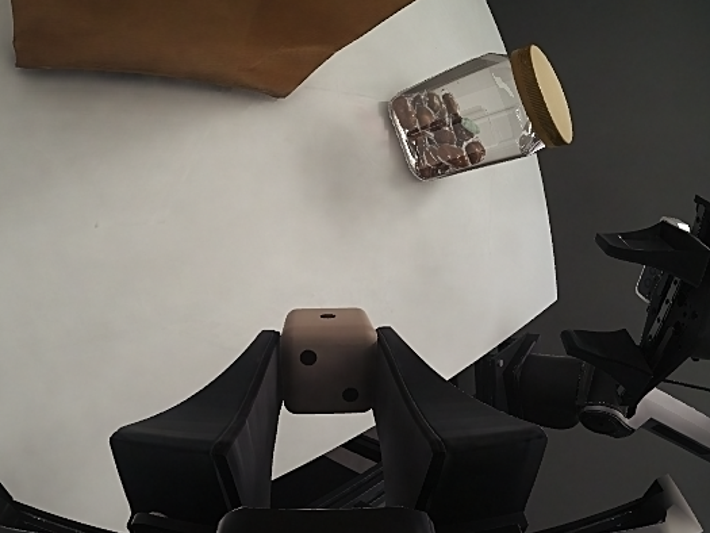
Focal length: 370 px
1. Given the point at (258,444) and the point at (606,340), return the one closer to the camera.
The point at (258,444).
2. Given the lidded jar located at (445,117) and the die located at (326,376), return the one closer to the camera.
The die.
3. Given the point at (115,200) and the point at (564,181), return the one closer to the camera.
The point at (115,200).
